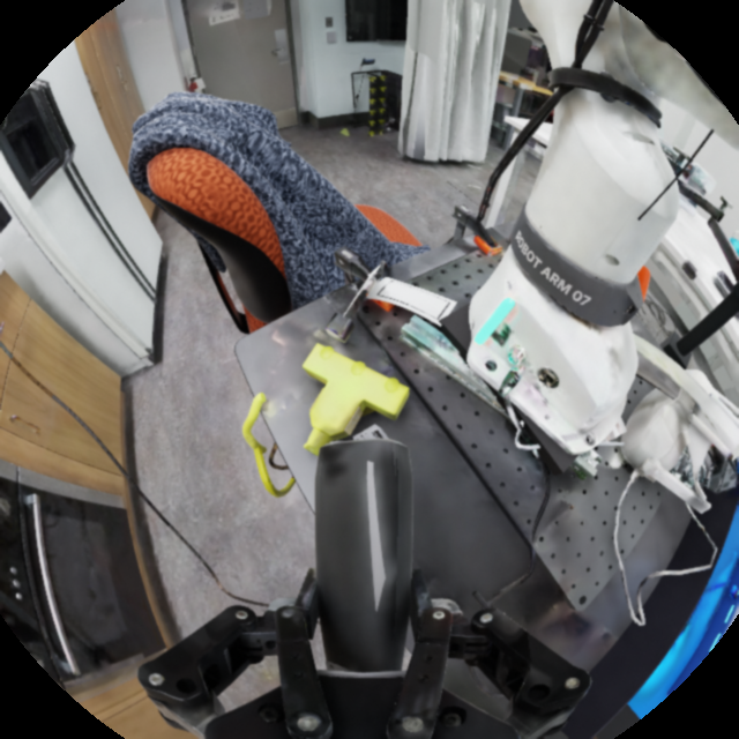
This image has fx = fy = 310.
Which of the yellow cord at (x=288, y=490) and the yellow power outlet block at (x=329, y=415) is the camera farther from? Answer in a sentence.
Between the yellow cord at (x=288, y=490) and the yellow power outlet block at (x=329, y=415), the one lying at greater depth is the yellow cord.
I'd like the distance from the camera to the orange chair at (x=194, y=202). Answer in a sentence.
The orange chair at (x=194, y=202) is at a depth of 27.9 cm.
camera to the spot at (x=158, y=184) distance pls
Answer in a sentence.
Along the camera's viewing axis, the spot at (x=158, y=184) is 26.3 cm out.
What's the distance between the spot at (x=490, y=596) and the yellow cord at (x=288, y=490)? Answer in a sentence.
The 3D distance between the spot at (x=490, y=596) and the yellow cord at (x=288, y=490) comes to 31.6 cm.
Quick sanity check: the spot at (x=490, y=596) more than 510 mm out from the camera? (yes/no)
no
